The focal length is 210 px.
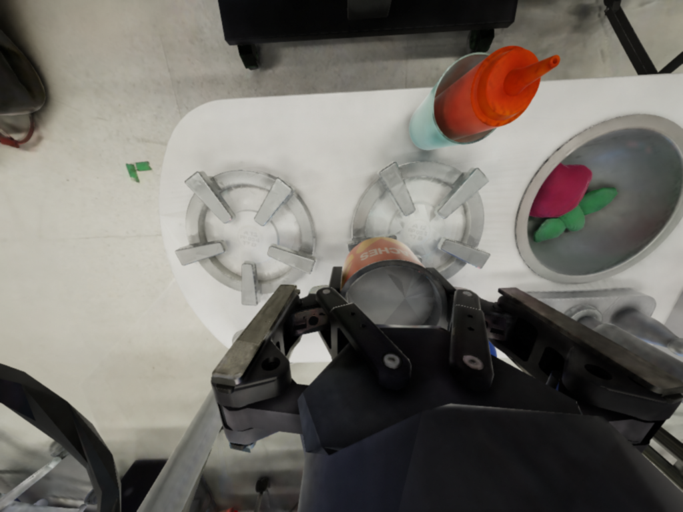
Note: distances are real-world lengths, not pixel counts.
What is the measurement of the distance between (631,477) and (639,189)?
36.4 cm

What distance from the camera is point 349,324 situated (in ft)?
0.279

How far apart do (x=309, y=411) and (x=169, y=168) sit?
253mm

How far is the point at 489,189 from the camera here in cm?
21.2

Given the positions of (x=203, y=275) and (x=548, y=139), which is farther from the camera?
(x=203, y=275)

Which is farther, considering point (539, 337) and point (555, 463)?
point (539, 337)

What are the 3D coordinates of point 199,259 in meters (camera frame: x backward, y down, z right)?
(-0.214, 0.004, -0.142)

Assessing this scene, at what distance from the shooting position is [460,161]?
0.204 metres

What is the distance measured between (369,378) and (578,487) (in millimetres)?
48

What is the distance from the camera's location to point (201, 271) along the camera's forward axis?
0.246 m

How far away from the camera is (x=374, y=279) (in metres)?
0.134

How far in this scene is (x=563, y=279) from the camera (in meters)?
0.239

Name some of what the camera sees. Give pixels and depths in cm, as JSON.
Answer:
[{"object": "backpack", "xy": [28, 94], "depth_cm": 52.9}, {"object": "orange bottle", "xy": [487, 104], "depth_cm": 10.9}, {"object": "pink toy", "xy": [561, 189], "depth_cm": 22.0}]

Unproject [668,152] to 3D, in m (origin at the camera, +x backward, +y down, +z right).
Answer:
(-0.202, -0.097, 0.307)

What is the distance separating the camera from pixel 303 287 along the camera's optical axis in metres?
0.251

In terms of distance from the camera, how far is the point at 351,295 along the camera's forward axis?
0.139 m

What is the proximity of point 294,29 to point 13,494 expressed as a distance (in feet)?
6.927

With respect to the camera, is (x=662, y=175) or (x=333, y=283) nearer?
(x=333, y=283)
